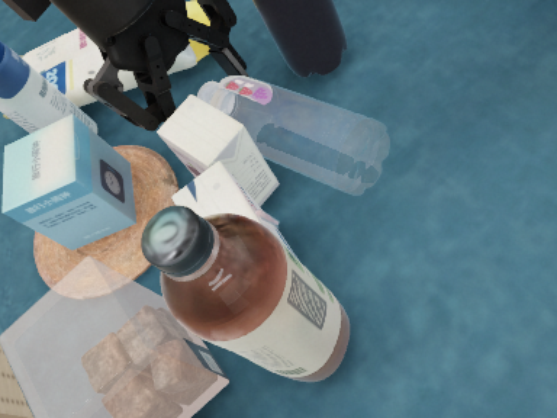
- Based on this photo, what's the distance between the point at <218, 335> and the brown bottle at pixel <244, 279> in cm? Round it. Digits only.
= 3
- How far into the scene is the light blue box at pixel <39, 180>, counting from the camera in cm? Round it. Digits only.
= 45
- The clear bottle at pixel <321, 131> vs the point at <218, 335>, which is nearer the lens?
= point at <218, 335>
